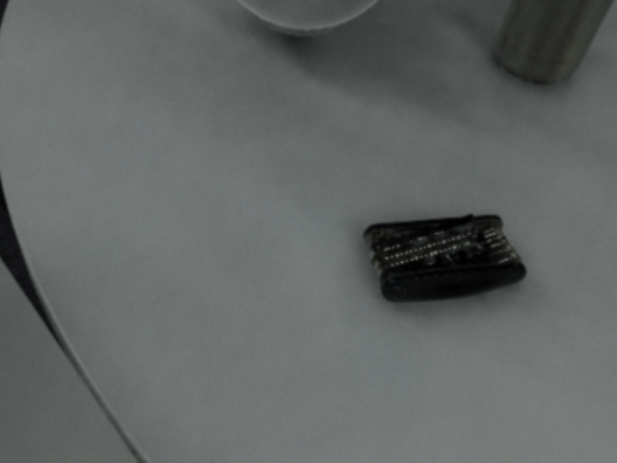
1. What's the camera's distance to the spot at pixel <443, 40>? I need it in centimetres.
58.4 cm
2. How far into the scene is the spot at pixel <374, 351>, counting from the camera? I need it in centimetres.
39.6 cm
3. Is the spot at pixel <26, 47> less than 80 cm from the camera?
yes
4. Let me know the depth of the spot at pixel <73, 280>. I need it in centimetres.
40.0 cm
